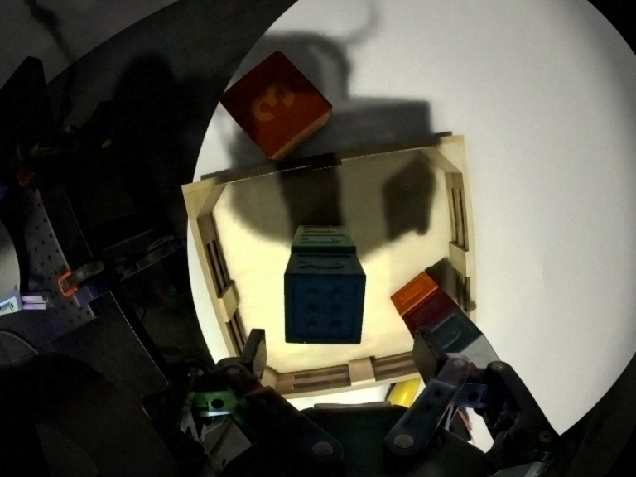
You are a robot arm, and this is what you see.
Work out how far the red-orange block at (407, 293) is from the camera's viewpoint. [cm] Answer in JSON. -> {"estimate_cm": 34.5}
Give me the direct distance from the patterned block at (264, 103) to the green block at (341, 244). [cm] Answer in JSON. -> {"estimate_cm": 14.1}
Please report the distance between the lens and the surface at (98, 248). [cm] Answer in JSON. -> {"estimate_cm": 36.1}
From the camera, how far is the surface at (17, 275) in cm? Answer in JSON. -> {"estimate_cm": 30.9}
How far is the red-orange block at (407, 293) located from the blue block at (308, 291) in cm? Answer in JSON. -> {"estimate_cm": 18.4}
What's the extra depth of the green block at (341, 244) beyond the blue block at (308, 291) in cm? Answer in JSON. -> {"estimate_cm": 5.8}
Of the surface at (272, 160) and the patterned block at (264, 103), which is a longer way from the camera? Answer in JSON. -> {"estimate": "surface at (272, 160)"}
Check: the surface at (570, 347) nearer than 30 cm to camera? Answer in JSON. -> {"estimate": false}
